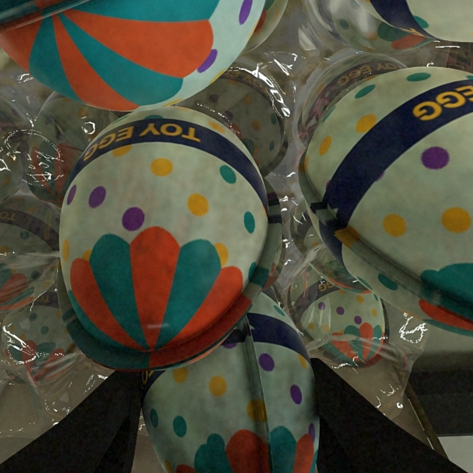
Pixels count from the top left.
Seen from the camera, the toy egg near 199,260 lies at a depth of 5.7cm.
Edge to edge, the toy egg near 199,260 spans 4.2cm.
